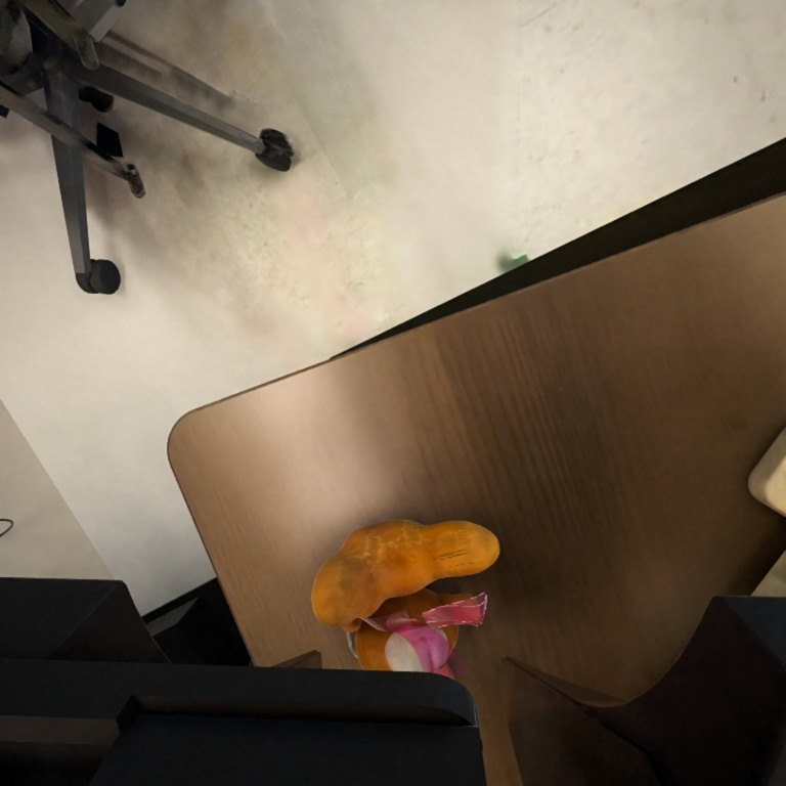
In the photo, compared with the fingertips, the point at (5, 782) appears lower.
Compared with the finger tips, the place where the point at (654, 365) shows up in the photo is higher.
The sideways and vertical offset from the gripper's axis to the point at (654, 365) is 8.3 centimetres right and 9.1 centimetres up.
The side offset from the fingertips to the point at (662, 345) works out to 8.5 centimetres right.
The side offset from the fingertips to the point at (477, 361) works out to 2.2 centimetres right.
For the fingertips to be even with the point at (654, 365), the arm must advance 4.2 centimetres.
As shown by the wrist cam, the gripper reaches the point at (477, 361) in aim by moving up.
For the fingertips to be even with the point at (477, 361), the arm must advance 4.3 centimetres.
